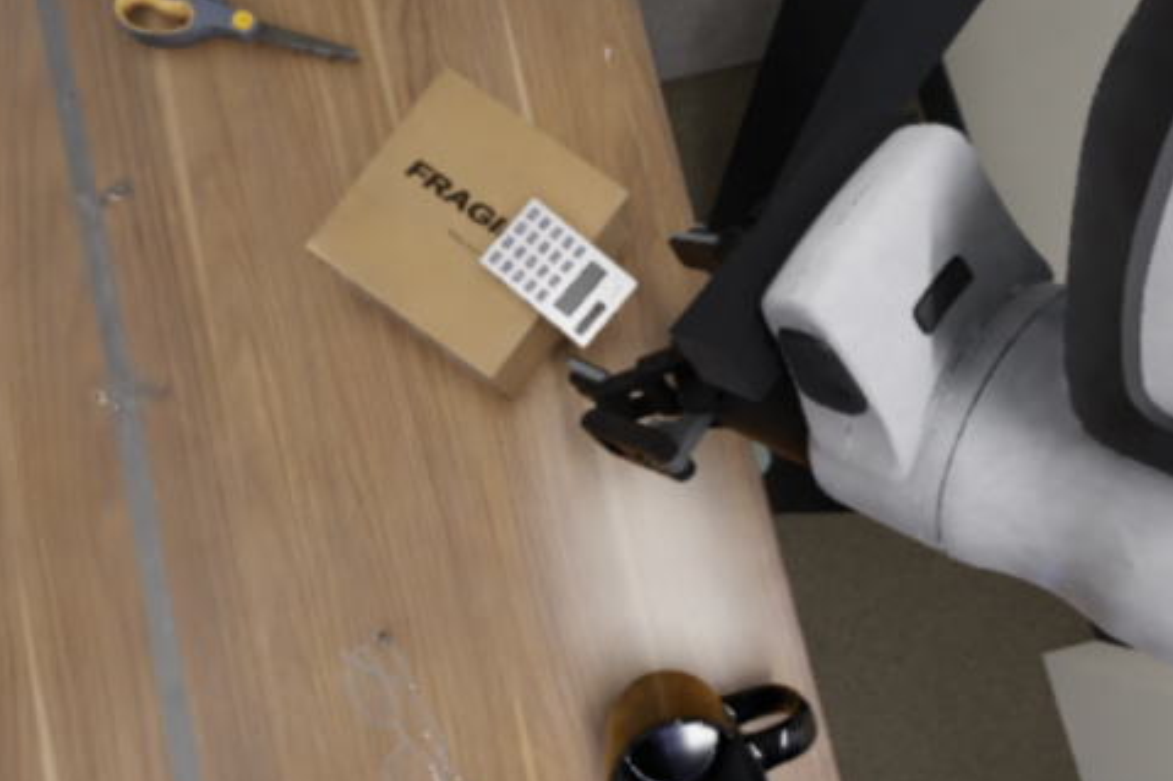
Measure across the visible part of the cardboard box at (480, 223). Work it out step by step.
Real size: about 15.6 cm
Opposite edges: (406, 328), (545, 134)
Apparent size = sqrt((545 - 406)^2 + (328 - 134)^2) = 239 px
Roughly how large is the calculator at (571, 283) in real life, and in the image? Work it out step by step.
Real size: about 8.8 cm
Opposite edges: (504, 228), (612, 317)
Apparent size = sqrt((612 - 504)^2 + (317 - 228)^2) = 140 px
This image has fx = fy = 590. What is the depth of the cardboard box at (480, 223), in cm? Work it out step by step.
Distance = focal length * real size / apparent size = 590 * 15.6 / 239 = 38.5 cm
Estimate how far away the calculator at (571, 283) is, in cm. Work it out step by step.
Distance = focal length * real size / apparent size = 590 * 8.8 / 140 = 37.1 cm
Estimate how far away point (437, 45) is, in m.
0.484
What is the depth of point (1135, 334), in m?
0.105
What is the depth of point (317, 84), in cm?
48.2
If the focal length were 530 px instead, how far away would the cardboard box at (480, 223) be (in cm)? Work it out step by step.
Distance = focal length * real size / apparent size = 530 * 15.6 / 239 = 34.6 cm
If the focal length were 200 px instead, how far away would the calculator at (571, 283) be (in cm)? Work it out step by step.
Distance = focal length * real size / apparent size = 200 * 8.8 / 140 = 12.6 cm
